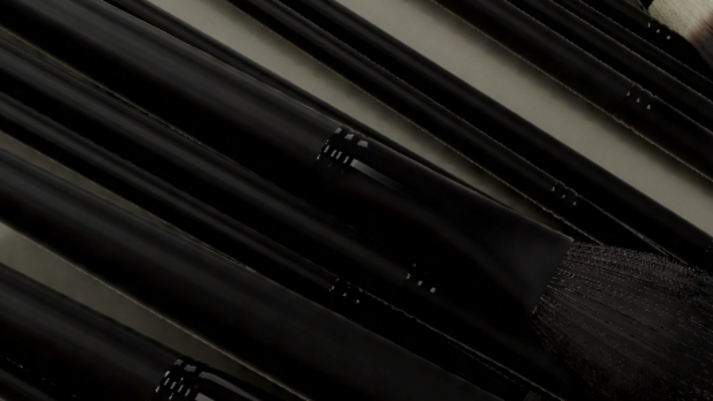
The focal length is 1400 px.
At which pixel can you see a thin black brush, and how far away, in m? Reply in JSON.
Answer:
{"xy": [184, 205], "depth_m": 0.240}

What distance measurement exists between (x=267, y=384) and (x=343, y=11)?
0.255ft

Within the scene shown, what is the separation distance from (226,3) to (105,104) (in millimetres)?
41

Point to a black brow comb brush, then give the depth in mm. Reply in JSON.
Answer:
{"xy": [428, 117], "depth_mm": 263}

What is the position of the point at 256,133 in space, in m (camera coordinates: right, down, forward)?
(-0.017, -0.011, 0.243)

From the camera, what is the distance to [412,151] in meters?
0.256

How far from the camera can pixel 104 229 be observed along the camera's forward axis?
0.730 ft

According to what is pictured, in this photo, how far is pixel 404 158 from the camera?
24.4 centimetres

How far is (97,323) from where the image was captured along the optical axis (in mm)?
217

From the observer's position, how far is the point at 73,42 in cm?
25.0

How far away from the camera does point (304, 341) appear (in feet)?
0.716

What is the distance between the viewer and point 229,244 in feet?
0.784

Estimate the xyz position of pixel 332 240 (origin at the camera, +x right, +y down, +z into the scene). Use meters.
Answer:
(-0.004, 0.007, 0.239)

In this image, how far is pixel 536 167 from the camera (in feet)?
0.853
